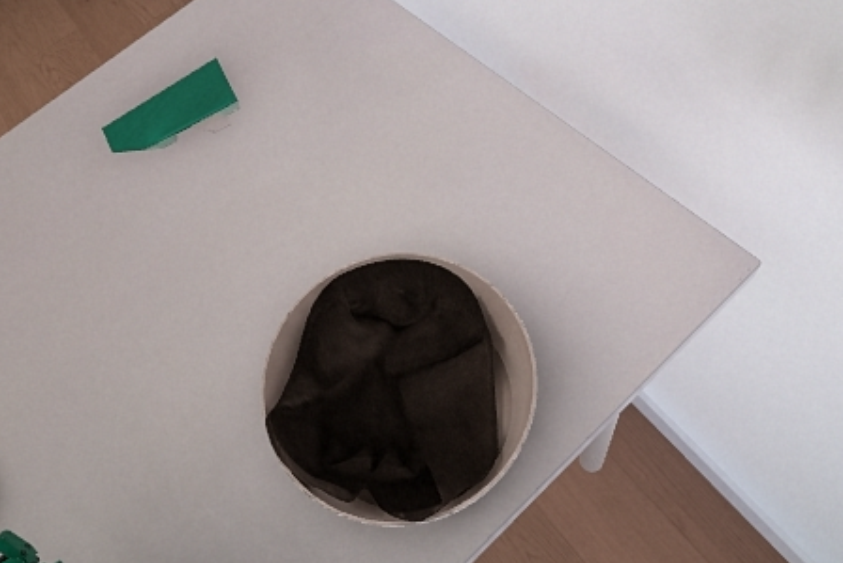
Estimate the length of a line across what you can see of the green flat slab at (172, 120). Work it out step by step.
Real size ≈ 13.8 cm
Edges: (120, 152), (230, 86)
Size in the image = sqrt((230 - 120)^2 + (152 - 86)^2) = 128 px
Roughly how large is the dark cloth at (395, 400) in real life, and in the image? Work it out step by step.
Real size ≈ 18.6 cm
Edges: (356, 496), (450, 271)
Size in the image = sqrt((450 - 356)^2 + (496 - 271)^2) = 244 px
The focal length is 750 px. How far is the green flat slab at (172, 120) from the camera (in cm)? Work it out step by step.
Distance from the camera = focal length * real size / size in the image = 750 * 13.8 / 128 = 80.9 cm
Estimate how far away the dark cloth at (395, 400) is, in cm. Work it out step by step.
Distance from the camera = focal length * real size / size in the image = 750 * 18.6 / 244 = 57.2 cm
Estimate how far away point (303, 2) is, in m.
0.871
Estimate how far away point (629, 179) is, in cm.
66.9
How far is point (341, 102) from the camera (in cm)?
78.1
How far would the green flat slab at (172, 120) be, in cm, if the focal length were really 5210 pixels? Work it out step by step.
Distance from the camera = focal length * real size / size in the image = 5210 * 13.8 / 128 = 561.7 cm
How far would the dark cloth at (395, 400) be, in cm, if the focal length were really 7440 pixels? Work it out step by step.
Distance from the camera = focal length * real size / size in the image = 7440 * 18.6 / 244 = 567.1 cm
